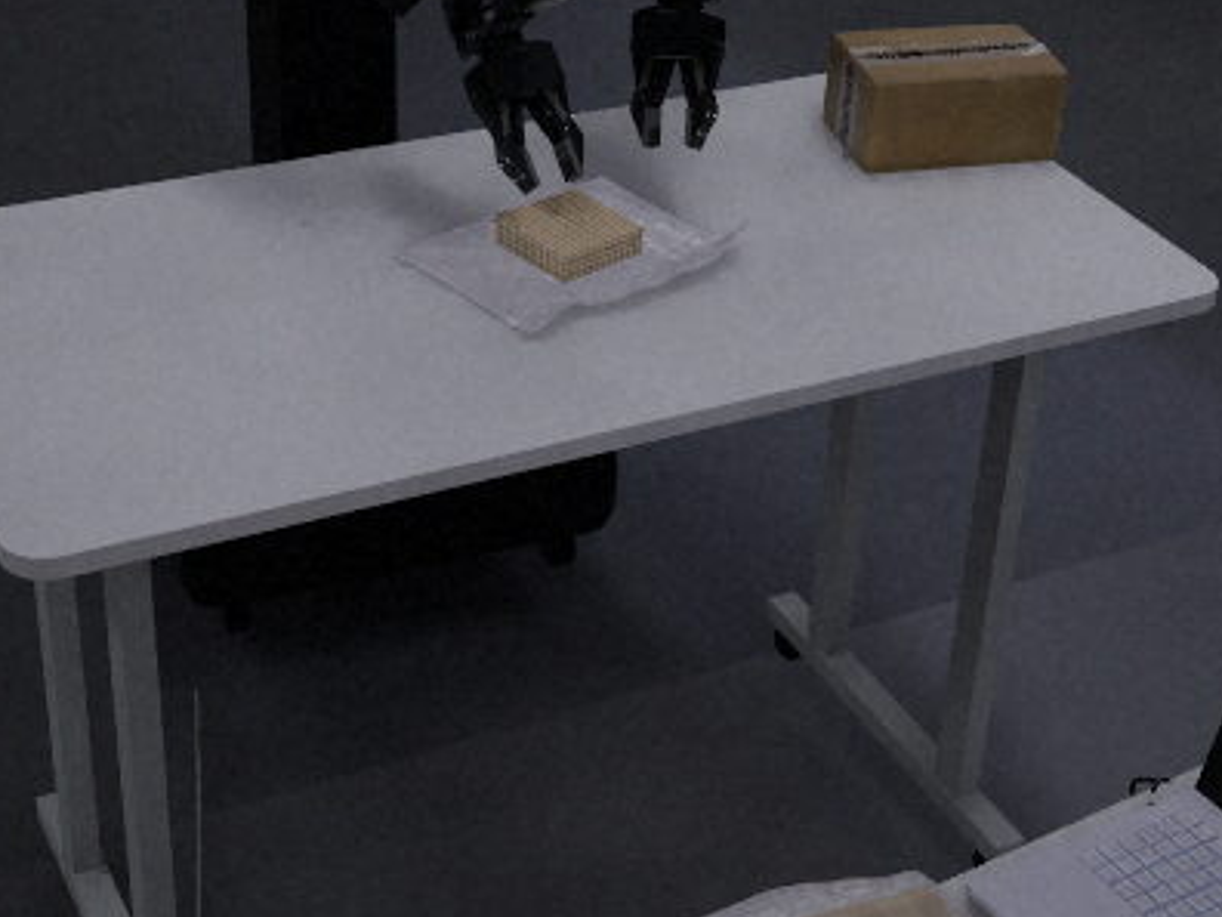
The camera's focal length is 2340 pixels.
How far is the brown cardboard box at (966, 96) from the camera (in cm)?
250.3
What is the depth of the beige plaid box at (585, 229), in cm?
227.9
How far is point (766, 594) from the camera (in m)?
3.19
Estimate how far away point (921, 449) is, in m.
3.54
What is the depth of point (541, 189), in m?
2.38
